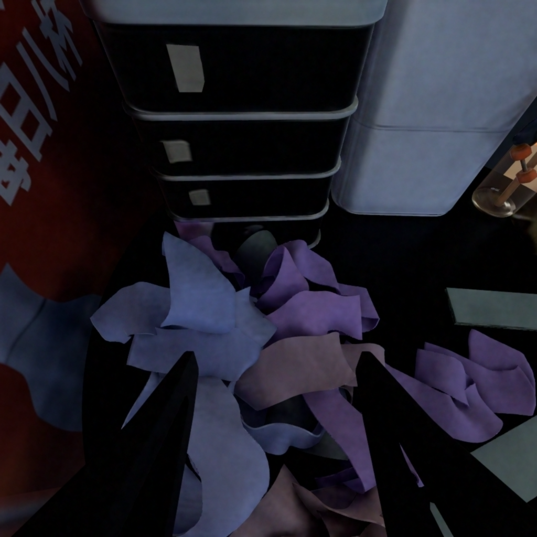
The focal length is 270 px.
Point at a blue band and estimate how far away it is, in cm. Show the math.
Position in the image: (210, 296)
Edge pixels: (169, 281), (231, 282)
Size in pixels = sqrt((231 - 169)**2 + (282 - 281)**2) = 62 px
Real size ~ 5.5 cm
Distance = focal length * real size / size in pixels = 270 * 5.5 / 62 = 24.0 cm
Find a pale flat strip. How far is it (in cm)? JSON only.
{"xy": [491, 308], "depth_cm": 35.3}
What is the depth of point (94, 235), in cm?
37.9
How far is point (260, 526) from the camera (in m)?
0.210
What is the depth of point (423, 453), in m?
0.063
